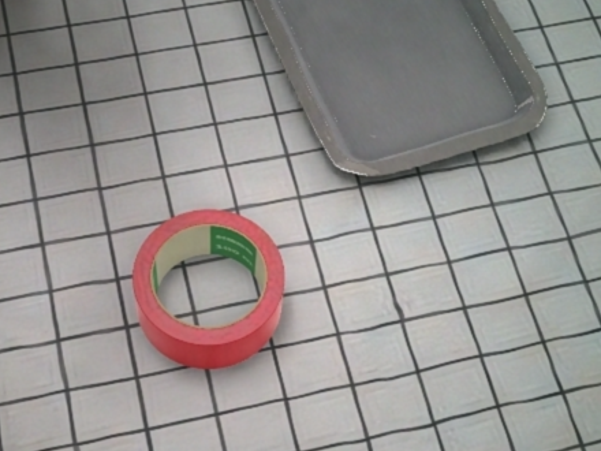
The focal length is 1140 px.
Taking depth into account, the red tape roll seen at (164, 252) and the surface at (511, 397) are 10.3 in apart.
From the viewpoint of this photo, the red tape roll seen at (164, 252) is 31.1 in away.
The vector from the surface at (503, 357) to the surface at (290, 399) has a length of 6.1 in.
Relative to the camera, the surface at (597, 100) is deeper than the surface at (421, 376) by 4.9 in.
